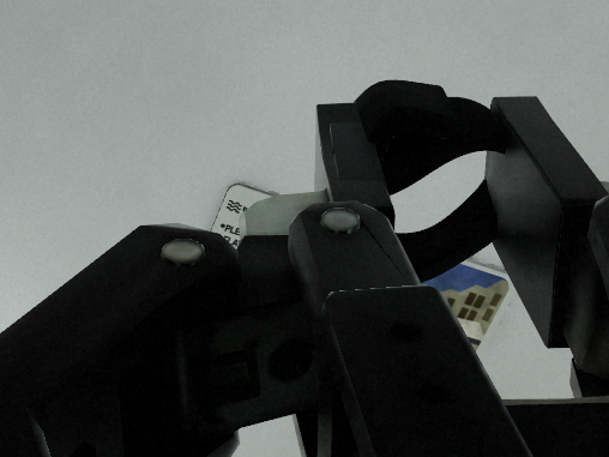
### Would you say the black band at (416, 114) or the surface at (219, 24) is farther from the camera? Answer in a sentence.
That would be the surface at (219, 24).

### Say the depth of the surface at (317, 77). Answer in a sentence.
The surface at (317, 77) sits about 281 mm away.

### What's the as-the-crow-flies distance from the black band at (416, 114) to the surface at (317, 77)? Tell me briefly.
Approximately 129 mm.

